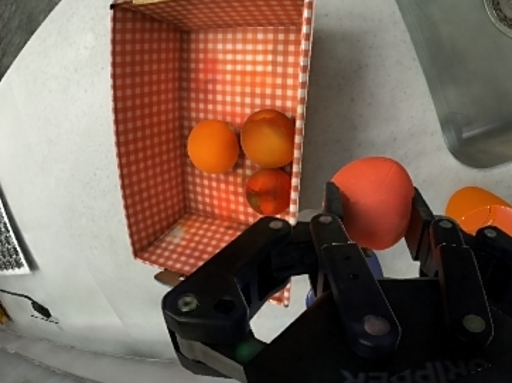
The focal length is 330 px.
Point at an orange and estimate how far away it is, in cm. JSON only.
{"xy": [211, 136], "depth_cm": 31.1}
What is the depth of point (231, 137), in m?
0.319
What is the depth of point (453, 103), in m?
0.411
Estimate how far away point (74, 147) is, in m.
0.420
